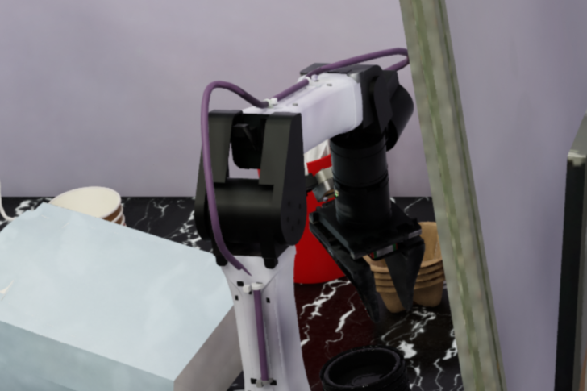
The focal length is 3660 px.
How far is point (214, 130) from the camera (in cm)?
350.4
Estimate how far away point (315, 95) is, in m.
3.59
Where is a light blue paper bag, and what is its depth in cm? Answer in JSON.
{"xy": [126, 343], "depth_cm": 384.9}
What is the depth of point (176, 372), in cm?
382.2
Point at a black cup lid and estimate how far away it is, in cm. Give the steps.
Location: (363, 370)
Edge pixels: (320, 380), (403, 359)
Span in pixels = √((403 − 320)² + (380 − 359)²) = 86 px
True span ≈ 9.0 cm
Depth = focal length × true span ÷ span in pixels = 3660 × 9.0 ÷ 86 = 383.0 cm
